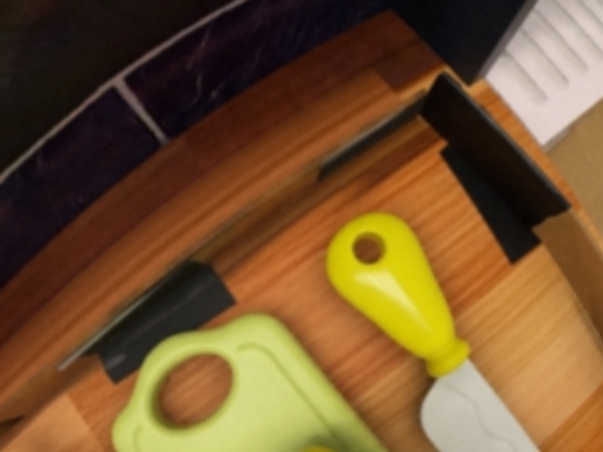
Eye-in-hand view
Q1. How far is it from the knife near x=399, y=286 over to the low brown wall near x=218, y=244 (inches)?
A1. They're about 2.4 inches apart.

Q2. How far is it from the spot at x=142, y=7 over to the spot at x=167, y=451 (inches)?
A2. They're about 5.3 inches apart.

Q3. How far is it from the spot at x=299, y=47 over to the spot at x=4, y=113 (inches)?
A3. They're about 4.3 inches apart.

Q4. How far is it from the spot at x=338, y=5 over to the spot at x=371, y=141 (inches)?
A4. They're about 2.2 inches apart.

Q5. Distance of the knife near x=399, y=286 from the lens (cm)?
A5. Roughly 13.1 centimetres.

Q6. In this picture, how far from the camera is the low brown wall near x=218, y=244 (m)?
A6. Roughly 0.139 metres from the viewpoint.

